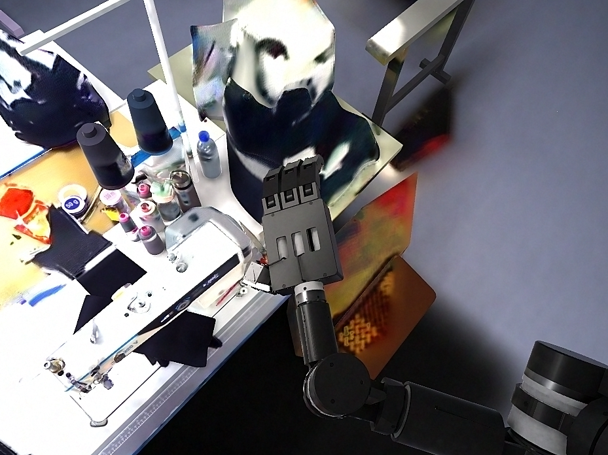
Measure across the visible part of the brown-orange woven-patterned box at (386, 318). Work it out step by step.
Physical span ≈ 22.2 cm
Edges: (359, 296), (408, 335)
Span in pixels = √((408 − 359)² + (335 − 296)²) = 63 px
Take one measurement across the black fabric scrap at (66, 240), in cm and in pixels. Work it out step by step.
Physical span ≈ 15.7 cm
Edges: (47, 269), (78, 224)
Span in pixels = √((78 − 47)² + (269 − 224)²) = 55 px
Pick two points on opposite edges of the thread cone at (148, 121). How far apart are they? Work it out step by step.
Physical span ≈ 7.5 cm
Edges: (134, 128), (162, 116)
Span in pixels = √((162 − 134)² + (128 − 116)²) = 30 px
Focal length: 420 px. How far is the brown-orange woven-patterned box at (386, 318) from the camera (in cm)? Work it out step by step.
Depth = focal length × physical span / span in pixels = 420 × 22.2 / 63 = 148.0 cm
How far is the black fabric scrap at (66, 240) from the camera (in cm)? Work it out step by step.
Depth = focal length × physical span / span in pixels = 420 × 15.7 / 55 = 119.9 cm
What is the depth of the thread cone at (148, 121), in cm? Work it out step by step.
Depth = focal length × physical span / span in pixels = 420 × 7.5 / 30 = 105.0 cm
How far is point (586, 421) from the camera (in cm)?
46.9
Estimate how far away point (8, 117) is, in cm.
133.4
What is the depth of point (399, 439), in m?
0.524
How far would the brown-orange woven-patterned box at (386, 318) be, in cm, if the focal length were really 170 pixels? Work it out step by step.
Depth = focal length × physical span / span in pixels = 170 × 22.2 / 63 = 59.9 cm
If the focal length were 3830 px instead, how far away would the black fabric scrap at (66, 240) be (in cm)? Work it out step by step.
Depth = focal length × physical span / span in pixels = 3830 × 15.7 / 55 = 1093.3 cm
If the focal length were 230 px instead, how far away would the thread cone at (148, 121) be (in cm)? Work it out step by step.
Depth = focal length × physical span / span in pixels = 230 × 7.5 / 30 = 57.5 cm
